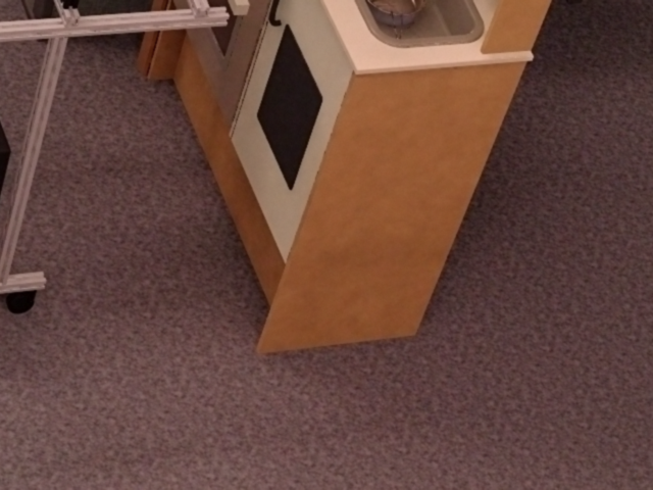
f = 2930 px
Query: the white door at (273, 128) further than 40 feet from cam
Result: No
Query: Looking at this photo, what's the depth of the spot at (20, 282)?
Result: 14.7 feet
Query: Any idea how far the spot at (556, 405) is from the white door at (273, 128)?
Result: 2.2 feet
Query: depth of the spot at (220, 444)
Result: 14.6 feet
Query: Work out how far the spot at (109, 374) is from the camera's viewpoint.
Result: 14.7 feet
Query: How far from the camera would you say the spot at (269, 192) is?
Result: 14.7 feet
Query: How far is the spot at (544, 293) from me, looking through this camera?
Result: 15.9 feet
Query: Find the distance between the spot at (273, 226) and the camera.
Result: 14.7 feet
